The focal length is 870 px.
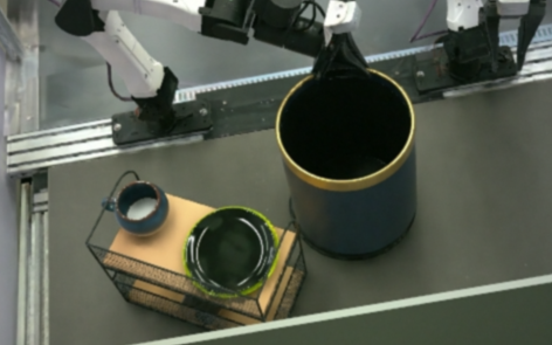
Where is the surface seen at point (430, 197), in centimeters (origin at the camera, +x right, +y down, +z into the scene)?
(28.9, 4.6, 161.3)

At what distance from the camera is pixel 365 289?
60.60 inches

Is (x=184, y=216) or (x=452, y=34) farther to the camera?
(x=452, y=34)

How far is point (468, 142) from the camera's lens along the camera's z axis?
65.36 inches

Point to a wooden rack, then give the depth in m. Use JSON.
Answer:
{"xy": [165, 246], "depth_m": 1.432}

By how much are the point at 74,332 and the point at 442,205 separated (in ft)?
2.333

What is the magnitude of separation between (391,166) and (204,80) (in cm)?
60.3

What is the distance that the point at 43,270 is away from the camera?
5.430 feet

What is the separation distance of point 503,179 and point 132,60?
713mm

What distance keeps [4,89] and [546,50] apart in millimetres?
1134

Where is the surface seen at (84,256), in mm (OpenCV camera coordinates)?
(-361, 159, 1635)

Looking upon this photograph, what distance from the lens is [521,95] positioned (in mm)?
1697

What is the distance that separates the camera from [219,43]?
1.844 m

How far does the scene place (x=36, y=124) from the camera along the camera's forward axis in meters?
1.794

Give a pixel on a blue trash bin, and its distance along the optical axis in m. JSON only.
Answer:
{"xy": [318, 201], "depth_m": 1.403}

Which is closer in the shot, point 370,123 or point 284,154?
point 284,154

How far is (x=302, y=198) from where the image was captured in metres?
1.438

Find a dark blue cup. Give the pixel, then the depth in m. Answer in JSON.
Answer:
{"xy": [135, 206], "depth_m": 1.469}

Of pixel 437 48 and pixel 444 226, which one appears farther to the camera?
pixel 437 48

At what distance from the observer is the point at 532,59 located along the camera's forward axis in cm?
173.5
